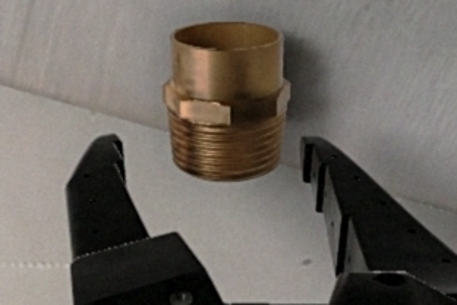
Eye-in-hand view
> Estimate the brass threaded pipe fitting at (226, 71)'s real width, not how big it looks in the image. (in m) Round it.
About 0.03 metres.
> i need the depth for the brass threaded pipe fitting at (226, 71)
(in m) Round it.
About 0.16 metres.
